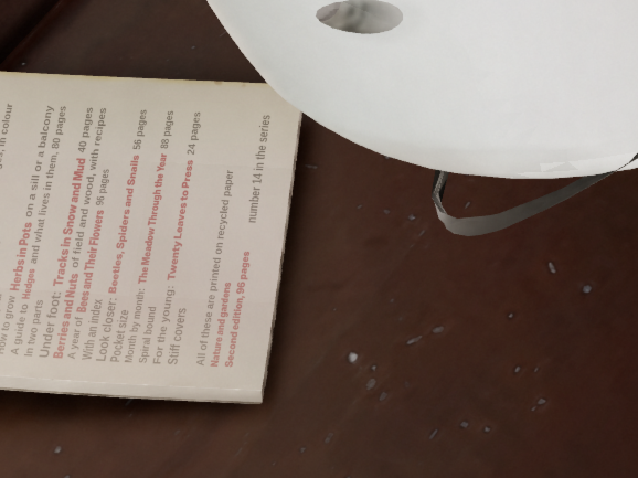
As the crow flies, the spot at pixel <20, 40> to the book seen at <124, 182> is 99 millimeters.
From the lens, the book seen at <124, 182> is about 1047 millimeters away.
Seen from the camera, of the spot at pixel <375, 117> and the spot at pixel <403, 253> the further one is the spot at pixel <403, 253>.
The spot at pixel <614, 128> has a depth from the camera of 513 millimeters.
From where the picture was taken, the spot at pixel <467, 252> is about 1025 millimeters away.
